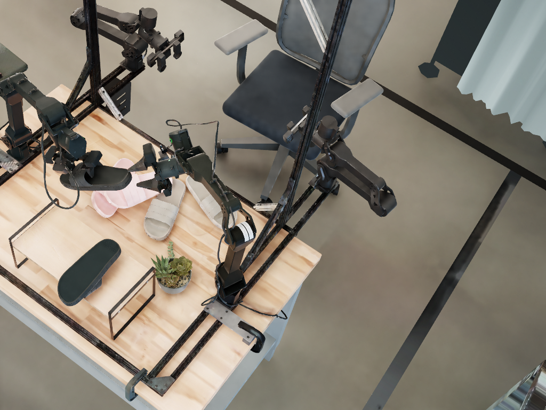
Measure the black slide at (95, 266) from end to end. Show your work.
True span: about 23.4 cm
Endpoints: (60, 299), (119, 245)
Span in pixels = sqrt((119 - 60)^2 + (299 - 245)^2) = 80 px
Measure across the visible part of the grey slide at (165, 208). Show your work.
True span: about 9.8 cm
Endpoints: (150, 203), (177, 213)
Span in pixels = sqrt((177 - 150)^2 + (213 - 203)^2) = 29 px
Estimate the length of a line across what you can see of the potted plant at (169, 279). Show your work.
True span: about 11.7 cm
Endpoints: (169, 293), (171, 257)
Span in pixels = sqrt((171 - 169)^2 + (293 - 257)^2) = 36 px
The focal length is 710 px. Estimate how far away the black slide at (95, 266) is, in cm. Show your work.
Depth = focal length * true span / span in pixels = 710 * 23.4 / 80 = 207.7 cm
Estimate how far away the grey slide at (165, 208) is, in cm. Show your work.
Depth = focal length * true span / span in pixels = 710 * 9.8 / 29 = 239.9 cm
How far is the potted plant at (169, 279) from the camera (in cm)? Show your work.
Depth = focal length * true span / span in pixels = 710 * 11.7 / 36 = 230.8 cm
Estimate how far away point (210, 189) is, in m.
2.017
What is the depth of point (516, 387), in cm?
257.5
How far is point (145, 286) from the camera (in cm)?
230.8
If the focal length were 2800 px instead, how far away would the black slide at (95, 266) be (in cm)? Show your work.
Depth = focal length * true span / span in pixels = 2800 * 23.4 / 80 = 819.0 cm
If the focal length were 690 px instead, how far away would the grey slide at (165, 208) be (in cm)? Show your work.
Depth = focal length * true span / span in pixels = 690 * 9.8 / 29 = 233.2 cm
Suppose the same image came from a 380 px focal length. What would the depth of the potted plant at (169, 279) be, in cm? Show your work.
Depth = focal length * true span / span in pixels = 380 * 11.7 / 36 = 123.5 cm
